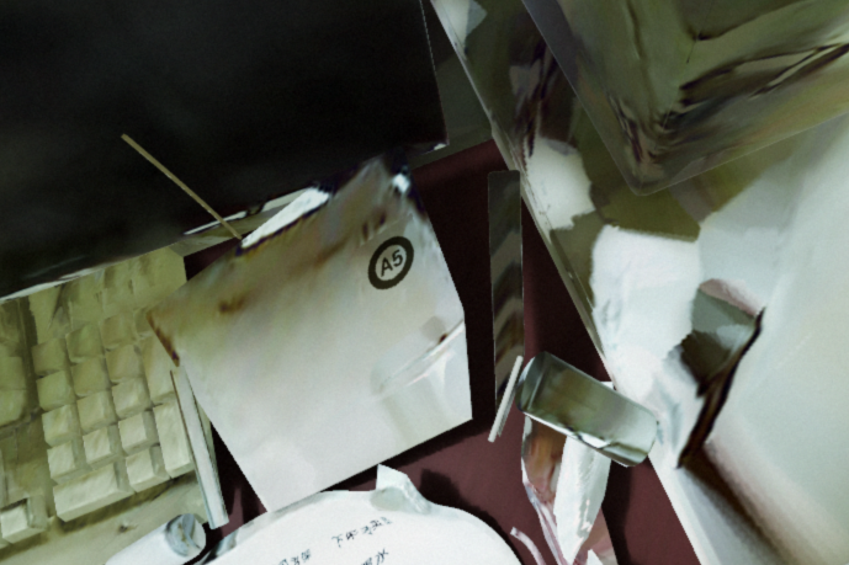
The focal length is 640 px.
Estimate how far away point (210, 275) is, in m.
0.353
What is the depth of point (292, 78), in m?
0.277
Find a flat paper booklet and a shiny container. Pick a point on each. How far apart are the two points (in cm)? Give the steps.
Flat paper booklet: pixel (346, 387), depth ≈ 34.2 cm
Shiny container: pixel (619, 431), depth ≈ 29.5 cm
Offset across the image ≈ 13.6 cm
Depth offset = 34.2 − 29.5 = 4.7 cm
Straight-line distance = √(offset across the image² + depth offset²) = √(13.6² + 4.7²) = 14.4 cm
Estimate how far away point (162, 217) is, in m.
0.331
